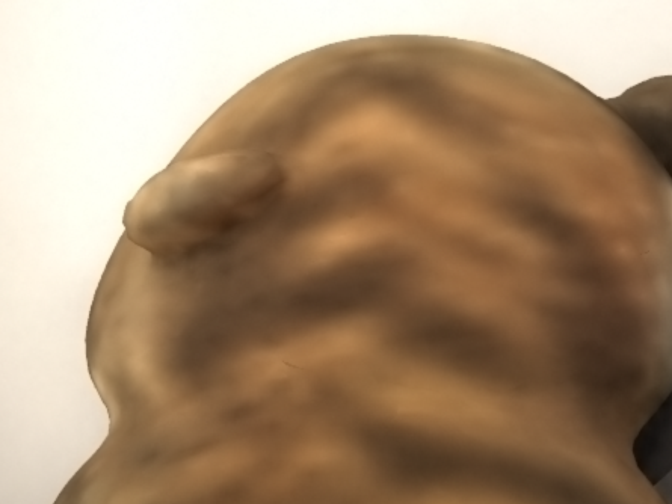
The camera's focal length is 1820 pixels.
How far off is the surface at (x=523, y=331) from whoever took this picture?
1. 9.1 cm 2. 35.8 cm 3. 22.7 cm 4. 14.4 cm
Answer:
4.
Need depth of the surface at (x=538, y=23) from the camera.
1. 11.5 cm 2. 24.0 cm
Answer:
2.
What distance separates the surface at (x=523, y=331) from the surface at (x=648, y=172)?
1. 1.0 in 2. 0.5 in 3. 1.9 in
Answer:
1.
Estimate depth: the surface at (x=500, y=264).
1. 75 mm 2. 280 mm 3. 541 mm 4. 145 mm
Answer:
4.
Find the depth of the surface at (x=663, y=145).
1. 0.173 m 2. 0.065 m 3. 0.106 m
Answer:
1.
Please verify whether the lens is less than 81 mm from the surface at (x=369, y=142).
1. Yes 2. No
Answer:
2.
